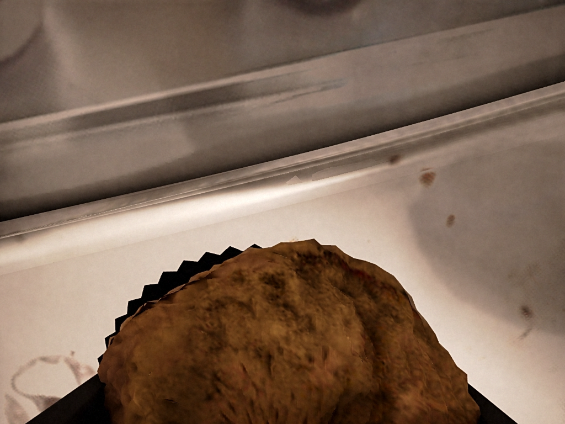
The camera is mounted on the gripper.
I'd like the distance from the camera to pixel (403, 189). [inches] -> Approximately 8.0 inches
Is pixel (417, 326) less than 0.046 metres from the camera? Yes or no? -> No
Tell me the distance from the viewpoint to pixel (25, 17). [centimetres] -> Approximately 20.1 centimetres
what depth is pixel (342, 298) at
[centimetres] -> Approximately 8.7 centimetres
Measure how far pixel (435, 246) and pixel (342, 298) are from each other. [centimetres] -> Approximately 12.9 centimetres
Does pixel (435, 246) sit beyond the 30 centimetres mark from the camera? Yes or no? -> No
